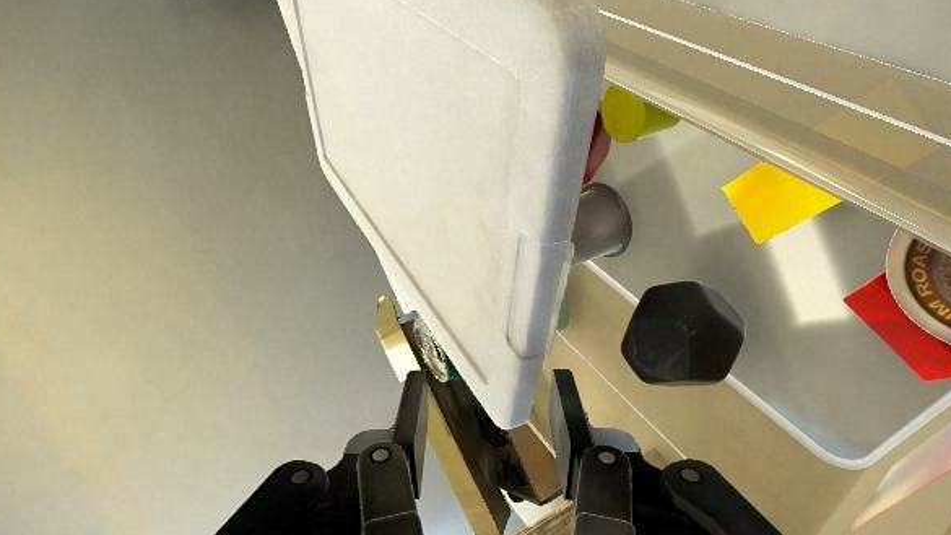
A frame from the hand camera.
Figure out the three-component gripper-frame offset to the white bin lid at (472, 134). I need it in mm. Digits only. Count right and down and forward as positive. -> [-6, -75, +66]
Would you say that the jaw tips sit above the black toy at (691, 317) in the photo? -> no
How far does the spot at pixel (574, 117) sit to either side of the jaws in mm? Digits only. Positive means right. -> +24
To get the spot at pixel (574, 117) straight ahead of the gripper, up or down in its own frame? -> up
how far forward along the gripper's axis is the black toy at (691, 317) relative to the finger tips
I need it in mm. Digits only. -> 76
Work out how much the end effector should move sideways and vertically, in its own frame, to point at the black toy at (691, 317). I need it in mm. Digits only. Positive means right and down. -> [+102, +11]
